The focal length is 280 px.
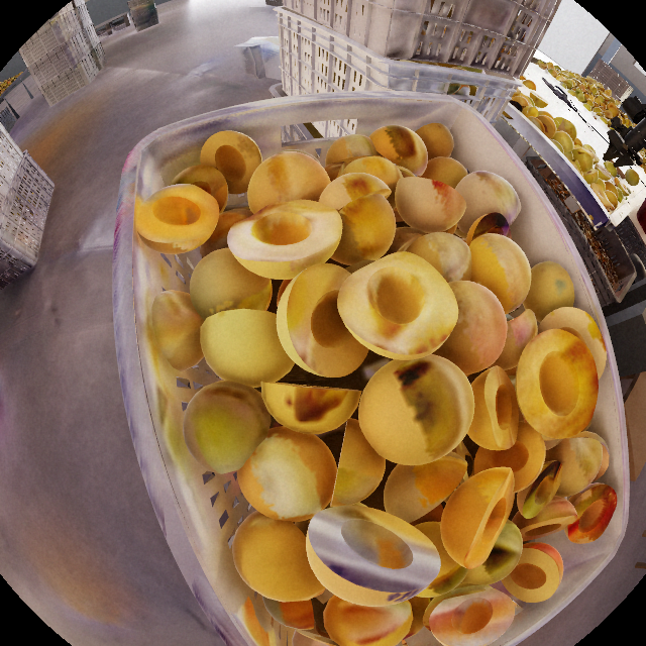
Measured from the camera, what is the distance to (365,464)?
0.432 ft

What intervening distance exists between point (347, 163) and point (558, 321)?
0.235 m

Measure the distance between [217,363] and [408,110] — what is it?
11.49 inches

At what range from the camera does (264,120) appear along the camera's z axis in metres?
0.203

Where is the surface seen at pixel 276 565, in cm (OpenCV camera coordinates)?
(-2.4, 12.2, 10.4)

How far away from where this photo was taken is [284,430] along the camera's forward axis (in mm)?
153

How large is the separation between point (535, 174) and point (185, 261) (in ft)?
3.061

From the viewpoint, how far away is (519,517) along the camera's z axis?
147mm

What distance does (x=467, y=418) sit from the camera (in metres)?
0.123

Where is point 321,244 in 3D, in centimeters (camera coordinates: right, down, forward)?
(-0.1, -4.3, 14.9)

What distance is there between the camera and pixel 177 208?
19.1 centimetres

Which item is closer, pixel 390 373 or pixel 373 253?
pixel 390 373

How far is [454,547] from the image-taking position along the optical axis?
4.00 inches

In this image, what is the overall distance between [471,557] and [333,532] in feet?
0.271

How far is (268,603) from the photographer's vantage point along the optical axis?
4.72 inches

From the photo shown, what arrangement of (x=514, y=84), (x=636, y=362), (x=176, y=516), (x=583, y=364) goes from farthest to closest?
(x=636, y=362)
(x=514, y=84)
(x=583, y=364)
(x=176, y=516)

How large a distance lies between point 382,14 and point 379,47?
5.3cm

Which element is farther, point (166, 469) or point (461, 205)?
point (461, 205)

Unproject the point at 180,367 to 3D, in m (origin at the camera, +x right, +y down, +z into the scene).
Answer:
(-0.096, 0.030, 0.172)

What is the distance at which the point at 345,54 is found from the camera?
31.0cm

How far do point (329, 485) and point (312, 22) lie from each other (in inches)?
26.50

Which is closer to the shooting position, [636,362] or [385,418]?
[385,418]

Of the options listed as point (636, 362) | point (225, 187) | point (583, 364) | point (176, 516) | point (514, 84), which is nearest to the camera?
point (176, 516)
